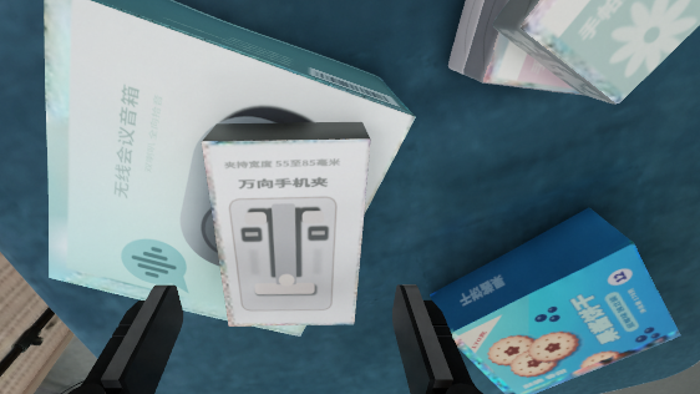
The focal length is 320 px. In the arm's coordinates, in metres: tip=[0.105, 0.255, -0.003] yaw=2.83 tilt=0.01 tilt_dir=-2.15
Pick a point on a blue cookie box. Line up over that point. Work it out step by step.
Blue cookie box: pixel (600, 308)
Spot straight below the gripper: (291, 248)
Error right in the image: about 0.254 m
Error up in the image: about -0.123 m
Image right, in the arm's axes = (cos(yaw), sin(yaw)) = (cos(2.83), sin(2.83)) = (-0.952, 0.307)
Image up, in the arm's axes = (-sin(yaw), cos(yaw)) = (-0.307, -0.952)
Move = error right * image right + error up * image up = 0.254 * (-0.952, 0.307) + (-0.123) * (-0.307, -0.952) = (-0.204, 0.195) m
Goal = tip + move = (0.105, 0.255) + (-0.204, 0.195) = (-0.099, 0.450) m
Distance to move = sqrt((-0.204)^2 + 0.195^2) = 0.282 m
Already lined up (within 0.02 m)? 0.282 >= 0.02, so no
